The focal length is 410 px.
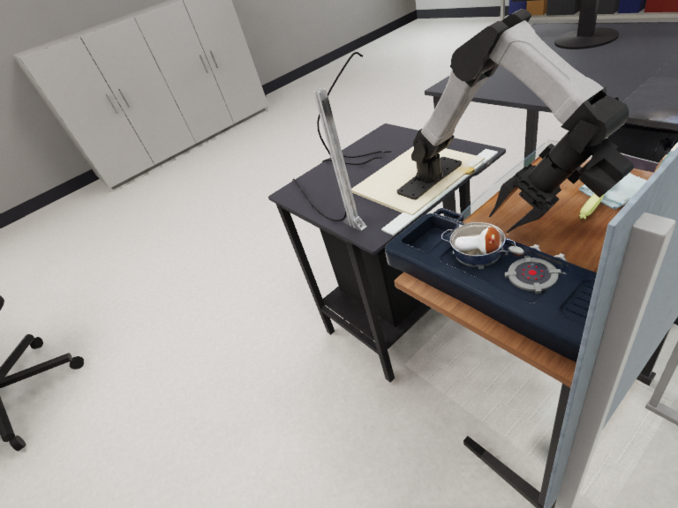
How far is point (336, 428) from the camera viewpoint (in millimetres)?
1364

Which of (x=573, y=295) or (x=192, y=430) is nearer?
(x=573, y=295)

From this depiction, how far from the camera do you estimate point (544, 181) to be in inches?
30.19

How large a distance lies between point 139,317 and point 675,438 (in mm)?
2127

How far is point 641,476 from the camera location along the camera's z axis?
1.068 metres

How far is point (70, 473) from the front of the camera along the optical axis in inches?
57.92

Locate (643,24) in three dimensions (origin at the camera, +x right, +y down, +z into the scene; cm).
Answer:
(108.3, -81.9, 145.9)

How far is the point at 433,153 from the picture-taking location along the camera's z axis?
1.000 m

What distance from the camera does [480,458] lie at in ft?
3.878

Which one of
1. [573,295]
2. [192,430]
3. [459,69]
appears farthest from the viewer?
[192,430]

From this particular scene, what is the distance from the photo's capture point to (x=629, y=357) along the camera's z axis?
0.530m

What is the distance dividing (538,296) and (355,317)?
0.846m

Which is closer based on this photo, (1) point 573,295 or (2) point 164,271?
(1) point 573,295

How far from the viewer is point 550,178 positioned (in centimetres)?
75.8

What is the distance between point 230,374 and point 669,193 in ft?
5.185

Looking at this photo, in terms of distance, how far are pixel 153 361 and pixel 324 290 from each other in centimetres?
81.0

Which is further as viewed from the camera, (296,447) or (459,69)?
(296,447)

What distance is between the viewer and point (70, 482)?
4.731 feet

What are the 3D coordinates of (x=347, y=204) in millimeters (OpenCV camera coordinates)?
(20, -121, 995)

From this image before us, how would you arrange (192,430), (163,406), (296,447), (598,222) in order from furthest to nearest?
(163,406) → (192,430) → (296,447) → (598,222)

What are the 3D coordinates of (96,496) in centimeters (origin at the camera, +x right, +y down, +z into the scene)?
(-81.7, 81.7, 138.1)

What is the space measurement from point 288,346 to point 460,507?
0.841 metres

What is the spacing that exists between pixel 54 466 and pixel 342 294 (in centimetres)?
123.7
